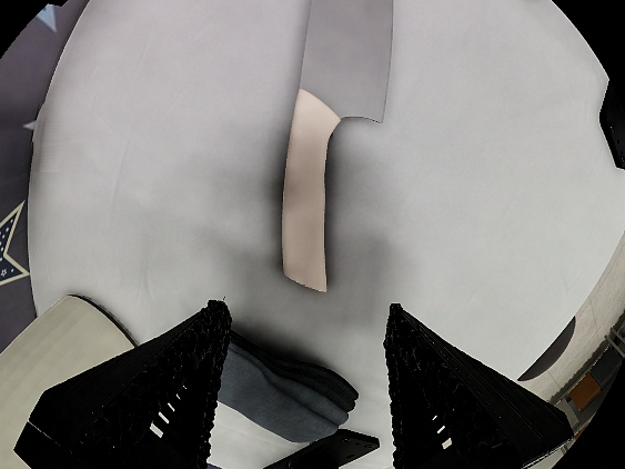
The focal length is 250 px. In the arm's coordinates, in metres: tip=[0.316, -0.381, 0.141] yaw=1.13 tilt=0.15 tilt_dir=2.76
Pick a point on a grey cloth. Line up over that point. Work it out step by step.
Grey cloth: at (253, 377)
Going straight down, the gripper lands at: (310, 261)
Offset right in the image ≈ -0.040 m
Offset up in the image ≈ -0.088 m
Image right, in the arm's axes = (cos(yaw), sin(yaw)) = (cos(1.13), sin(1.13)) = (0.427, 0.904)
Image up, in the arm's axes = (-sin(yaw), cos(yaw)) = (-0.904, 0.427)
Move = offset right × image right + offset up × image up = -0.040 × (0.427, 0.904) + (-0.088) × (-0.904, 0.427) = (0.062, -0.074) m
New position = tip + move = (0.316, -0.381) + (0.062, -0.074) = (0.378, -0.455) m
Length of the move = √(0.062² + (-0.074)²) = 0.097 m
Already lined up (within 0.02 m)? 0.097 ≥ 0.02, so no
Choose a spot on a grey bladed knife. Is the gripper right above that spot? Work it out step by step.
Grey bladed knife: at (343, 48)
Going straight down, the gripper lands at: (310, 261)
Offset right in the image ≈ 0.017 m
Offset up in the image ≈ 0.126 m
Image right, in the arm's axes = (cos(yaw), sin(yaw)) = (cos(1.13), sin(1.13)) = (0.427, 0.904)
Image up, in the arm's axes = (-sin(yaw), cos(yaw)) = (-0.904, 0.427)
Move = offset right × image right + offset up × image up = 0.017 × (0.427, 0.904) + 0.126 × (-0.904, 0.427) = (-0.107, 0.069) m
New position = tip + move = (0.316, -0.381) + (-0.107, 0.069) = (0.209, -0.312) m
Length of the move = √((-0.107)² + 0.069²) = 0.127 m
Lined up (within 0.02 m)? 0.127 ≥ 0.02, so no
